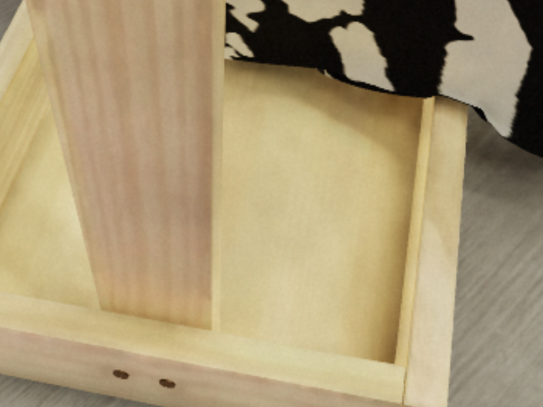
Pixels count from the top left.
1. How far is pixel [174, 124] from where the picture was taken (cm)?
21.8 cm.
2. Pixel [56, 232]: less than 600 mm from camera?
Yep.
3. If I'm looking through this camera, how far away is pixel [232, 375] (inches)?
11.9 in.
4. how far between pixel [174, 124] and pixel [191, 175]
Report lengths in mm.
22 mm.
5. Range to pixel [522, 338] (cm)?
37.2 cm.
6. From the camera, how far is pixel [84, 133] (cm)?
22.8 cm.
